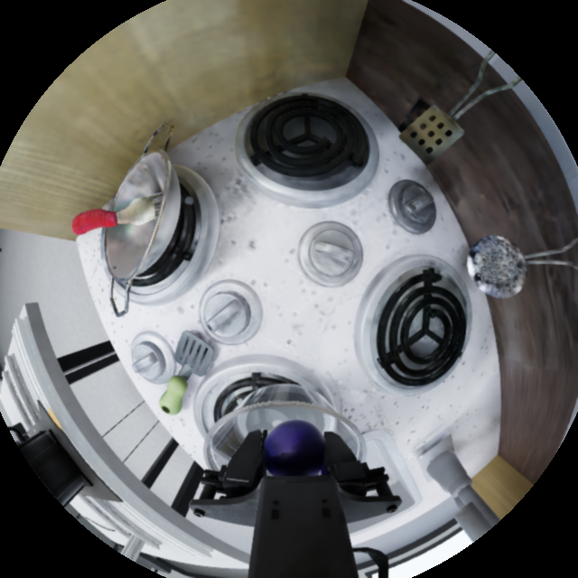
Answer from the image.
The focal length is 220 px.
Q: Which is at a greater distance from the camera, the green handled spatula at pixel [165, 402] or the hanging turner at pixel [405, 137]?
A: The green handled spatula is further.
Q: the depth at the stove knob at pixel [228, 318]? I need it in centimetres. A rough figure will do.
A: Approximately 15 centimetres.
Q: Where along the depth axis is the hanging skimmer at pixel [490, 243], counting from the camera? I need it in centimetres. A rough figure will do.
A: Depth: 9 centimetres.
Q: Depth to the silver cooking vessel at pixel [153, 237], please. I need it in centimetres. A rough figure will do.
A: Somewhere near 10 centimetres.
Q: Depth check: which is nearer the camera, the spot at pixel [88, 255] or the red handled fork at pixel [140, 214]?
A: The nearer one is the red handled fork at pixel [140, 214].
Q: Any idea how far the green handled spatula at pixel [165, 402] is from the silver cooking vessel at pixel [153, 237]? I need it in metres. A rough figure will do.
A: The distance is about 0.15 metres.
